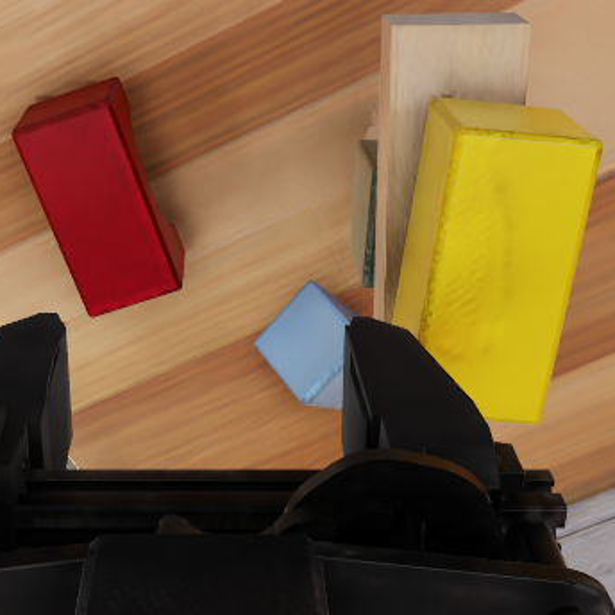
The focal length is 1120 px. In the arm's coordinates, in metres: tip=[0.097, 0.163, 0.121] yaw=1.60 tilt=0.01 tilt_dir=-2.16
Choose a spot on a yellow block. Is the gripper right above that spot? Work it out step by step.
Yellow block: at (519, 186)
Where the gripper would land: (216, 135)
Gap right in the picture ≈ 0.059 m
Gap up in the picture ≈ 0.025 m (as if seen from straight overhead; perspective puts the point's pixel below the landing spot)
Picture right, in the arm's axes = (cos(yaw), sin(yaw)) = (cos(1.60), sin(1.60)) = (-0.029, 1.000)
Picture up, in the arm's axes = (-sin(yaw), cos(yaw)) = (-1.000, -0.029)
Move = gap right × picture right + gap up × picture up = 0.059 × (-0.029, 1.000) + 0.025 × (-1.000, -0.029) = (-0.027, 0.058) m
Goal = tip + move = (0.097, 0.163) + (-0.027, 0.058) = (0.070, 0.221) m
Length of the move = √((-0.027)² + 0.058²) = 0.064 m
Lined up (within 0.02 m)? 0.064 ≥ 0.02, so no
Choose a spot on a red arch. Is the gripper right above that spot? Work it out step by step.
Red arch: at (106, 179)
Where the gripper would land: (216, 135)
Gap right in the picture ≈ -0.031 m
Gap up in the picture ≈ -0.004 m
Picture right, in the arm's axes = (cos(yaw), sin(yaw)) = (cos(1.60), sin(1.60)) = (-0.029, 1.000)
Picture up, in the arm's axes = (-sin(yaw), cos(yaw)) = (-1.000, -0.029)
Move = gap right × picture right + gap up × picture up = -0.031 × (-0.029, 1.000) + (-0.004) × (-1.000, -0.029) = (0.005, -0.031) m
Goal = tip + move = (0.097, 0.163) + (0.005, -0.031) = (0.102, 0.132) m
Length of the move = √(0.005² + (-0.031)²) = 0.031 m
Lined up (within 0.02 m)? 0.031 ≥ 0.02, so no
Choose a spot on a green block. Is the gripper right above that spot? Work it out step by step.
Green block: at (369, 201)
Where the gripper would land: (216, 135)
Gap right in the picture ≈ 0.036 m
Gap up in the picture ≈ 0.008 m (as if seen from straight overhead; perspective puts the point's pixel below the landing spot)
Picture right, in the arm's axes = (cos(yaw), sin(yaw)) = (cos(1.60), sin(1.60)) = (-0.029, 1.000)
Picture up, in the arm's axes = (-sin(yaw), cos(yaw)) = (-1.000, -0.029)
Move = gap right × picture right + gap up × picture up = 0.036 × (-0.029, 1.000) + 0.008 × (-1.000, -0.029) = (-0.009, 0.036) m
Goal = tip + move = (0.097, 0.163) + (-0.009, 0.036) = (0.088, 0.199) m
Length of the move = √((-0.009)² + 0.036²) = 0.037 m
Lined up (within 0.02 m)? 0.037 ≥ 0.02, so no
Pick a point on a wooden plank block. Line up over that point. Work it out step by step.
Wooden plank block: at (424, 56)
Where the gripper would land: (216, 135)
Gap right in the picture ≈ 0.044 m
Gap up in the picture ≈ 0.045 m
Picture right, in the arm's axes = (cos(yaw), sin(yaw)) = (cos(1.60), sin(1.60)) = (-0.029, 1.000)
Picture up, in the arm's axes = (-sin(yaw), cos(yaw)) = (-1.000, -0.029)
Move = gap right × picture right + gap up × picture up = 0.044 × (-0.029, 1.000) + 0.045 × (-1.000, -0.029) = (-0.046, 0.043) m
Goal = tip + move = (0.097, 0.163) + (-0.046, 0.043) = (0.051, 0.206) m
Length of the move = √((-0.046)² + 0.043²) = 0.063 m
Lined up to begin with (within 0.02 m)? 0.063 ≥ 0.02, so no
